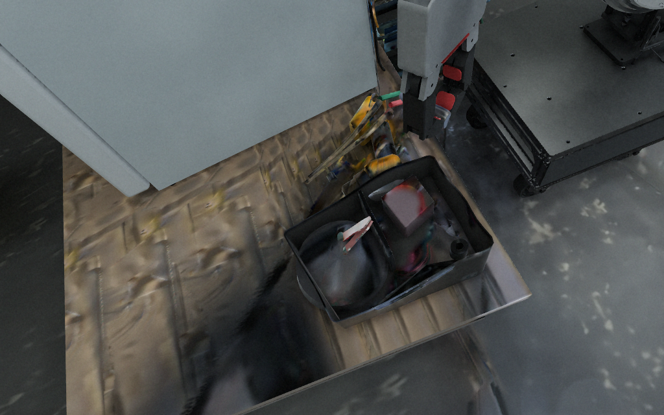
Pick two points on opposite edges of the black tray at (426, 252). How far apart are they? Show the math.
Physical size ≈ 33.6 cm
Edges: (296, 277), (470, 207)
Size in the image = √((470 - 296)² + (277 - 207)²) = 188 px
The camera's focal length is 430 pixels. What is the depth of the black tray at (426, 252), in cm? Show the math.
Depth = focal length · physical size / size in the image = 430 · 33.6 / 188 = 76.9 cm
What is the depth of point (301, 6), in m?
0.755
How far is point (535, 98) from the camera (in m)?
1.176
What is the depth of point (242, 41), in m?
0.761
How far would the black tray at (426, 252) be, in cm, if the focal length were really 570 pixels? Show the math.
Depth = focal length · physical size / size in the image = 570 · 33.6 / 188 = 101.9 cm
